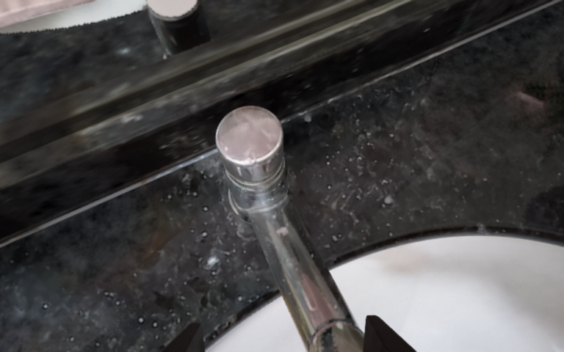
Side to side, the width of the chrome tap near <243, 134> is about 3.0 centimeters.
